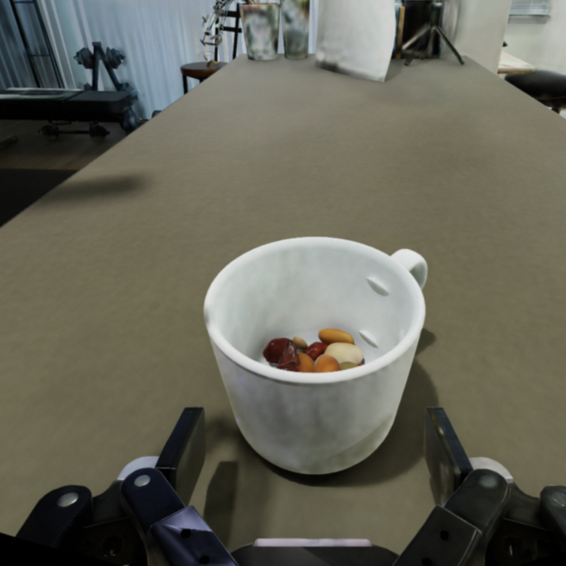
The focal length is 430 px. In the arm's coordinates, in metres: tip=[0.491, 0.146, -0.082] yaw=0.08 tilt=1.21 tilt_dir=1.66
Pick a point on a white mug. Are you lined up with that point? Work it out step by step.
White mug: at (339, 271)
Spot straight below the gripper: (313, 433)
Error right in the image ≈ 0.014 m
Error up in the image ≈ 0.060 m
Image right, in the arm's axes = (cos(yaw), sin(yaw)) = (cos(0.08), sin(0.08)) = (0.997, 0.080)
Image up, in the arm's axes = (-sin(yaw), cos(yaw)) = (-0.080, 0.997)
Move = error right × image right + error up × image up = 0.014 × (0.997, 0.080) + 0.060 × (-0.080, 0.997) = (0.009, 0.061) m
New position = tip + move = (0.491, 0.146) + (0.009, 0.061) = (0.500, 0.207) m
Length of the move = √(0.009² + 0.061²) = 0.062 m
Lined up (within 0.02 m)? 0.062 ≥ 0.02, so no
